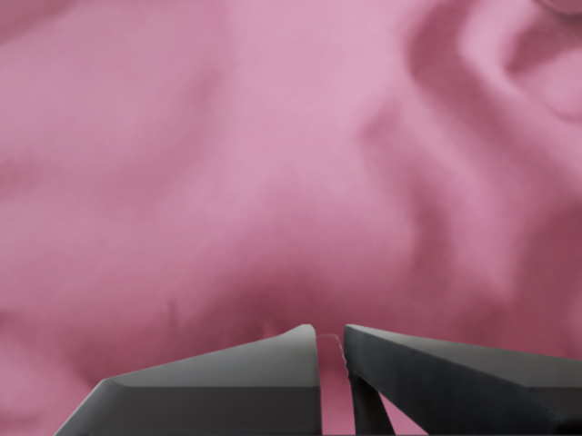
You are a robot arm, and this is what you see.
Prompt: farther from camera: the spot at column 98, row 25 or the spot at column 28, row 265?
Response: the spot at column 98, row 25

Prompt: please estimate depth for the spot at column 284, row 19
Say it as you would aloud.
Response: one hundred fifty millimetres

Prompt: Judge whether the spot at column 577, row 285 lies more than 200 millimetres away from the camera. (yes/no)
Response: no

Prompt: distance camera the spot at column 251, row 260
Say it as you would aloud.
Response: one hundred fourteen millimetres

